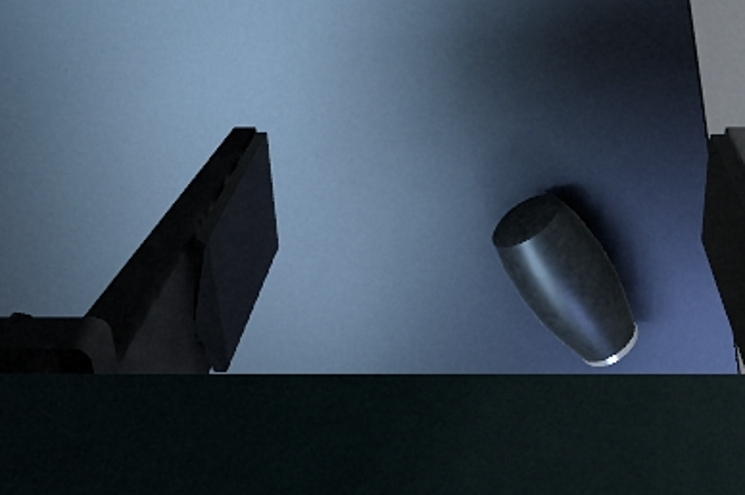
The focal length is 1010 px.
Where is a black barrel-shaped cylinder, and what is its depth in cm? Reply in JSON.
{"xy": [575, 286], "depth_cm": 27.0}
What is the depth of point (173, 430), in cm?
9.5
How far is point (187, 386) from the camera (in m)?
0.101
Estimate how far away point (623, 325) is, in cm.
28.1
